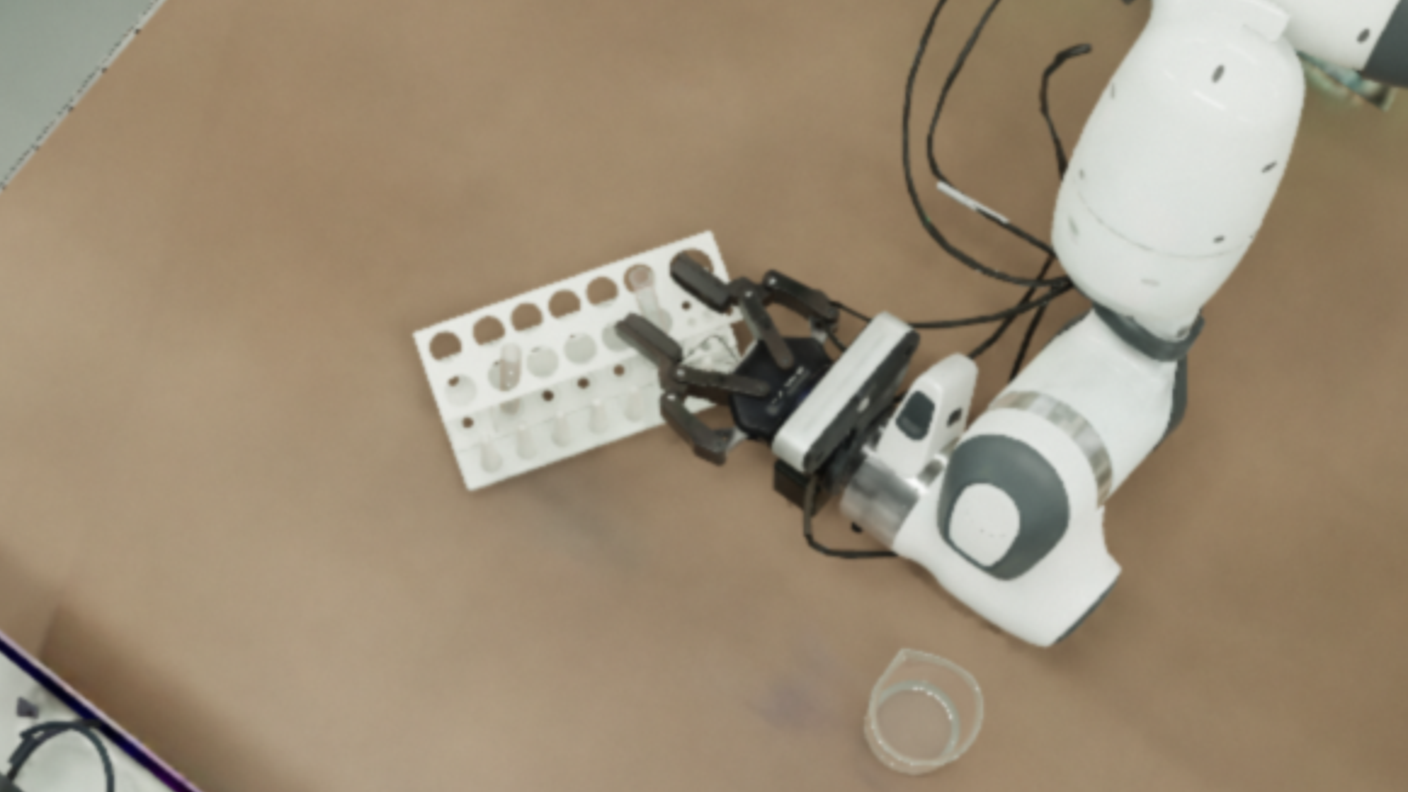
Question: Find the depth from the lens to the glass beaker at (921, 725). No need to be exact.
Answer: 1.8 m

